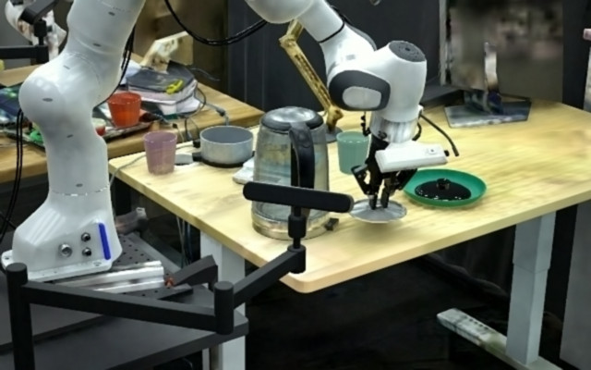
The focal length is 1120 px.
<question>Estimate the camera's range to the gray pot located at (239, 144).</question>
<answer>Roughly 2.52 metres from the viewpoint.</answer>
<question>Estimate the camera's range to the pink cup located at (156, 149).</question>
<answer>Roughly 2.46 metres from the viewpoint.</answer>
<question>Estimate the camera's range to point (189, 345).</question>
<answer>Roughly 1.97 metres from the viewpoint.</answer>
<question>Estimate the camera's range to the computer monitor located at (495, 65).</question>
<answer>Roughly 2.88 metres from the viewpoint.</answer>
<question>Estimate the camera's range to point (282, 368).</question>
<answer>Roughly 3.15 metres from the viewpoint.</answer>
